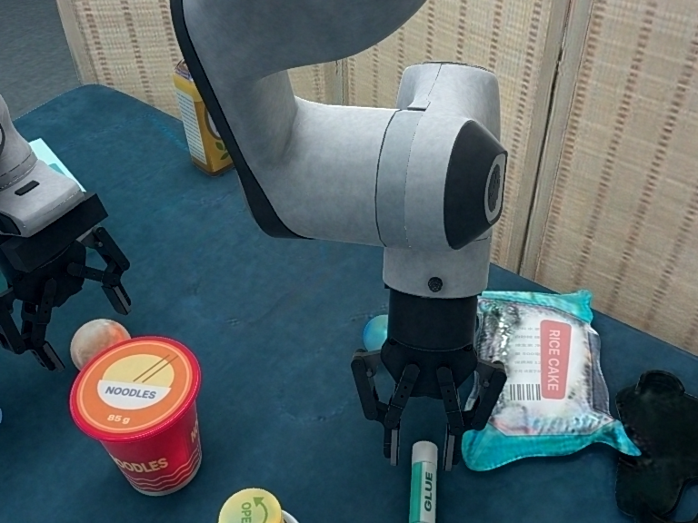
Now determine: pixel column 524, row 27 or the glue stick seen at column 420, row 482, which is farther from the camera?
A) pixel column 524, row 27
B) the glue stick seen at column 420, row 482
A
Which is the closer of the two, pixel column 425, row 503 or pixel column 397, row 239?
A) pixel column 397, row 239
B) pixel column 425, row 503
A
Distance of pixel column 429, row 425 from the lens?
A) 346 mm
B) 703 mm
B
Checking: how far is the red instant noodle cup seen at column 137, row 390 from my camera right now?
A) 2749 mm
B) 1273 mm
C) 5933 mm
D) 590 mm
D
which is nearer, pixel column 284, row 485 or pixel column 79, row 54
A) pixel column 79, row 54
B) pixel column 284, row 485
B
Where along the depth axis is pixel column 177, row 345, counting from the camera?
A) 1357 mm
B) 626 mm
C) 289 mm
B
